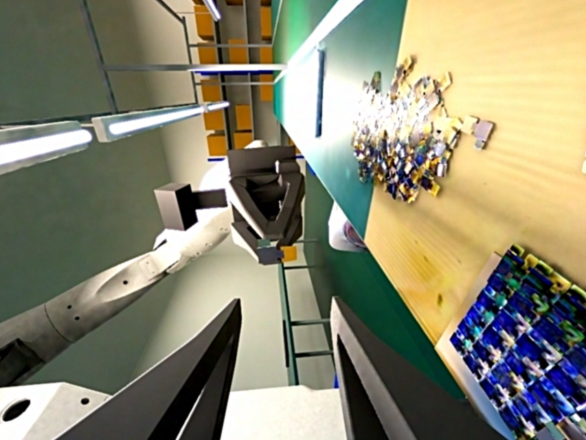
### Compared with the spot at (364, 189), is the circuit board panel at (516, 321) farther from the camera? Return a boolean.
false

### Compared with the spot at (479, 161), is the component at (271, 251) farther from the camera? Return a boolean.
false

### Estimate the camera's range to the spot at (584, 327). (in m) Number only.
0.129

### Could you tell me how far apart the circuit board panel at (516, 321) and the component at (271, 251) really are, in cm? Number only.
16.7

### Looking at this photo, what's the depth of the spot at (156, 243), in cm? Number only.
61.3

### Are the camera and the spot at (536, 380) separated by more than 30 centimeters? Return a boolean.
false

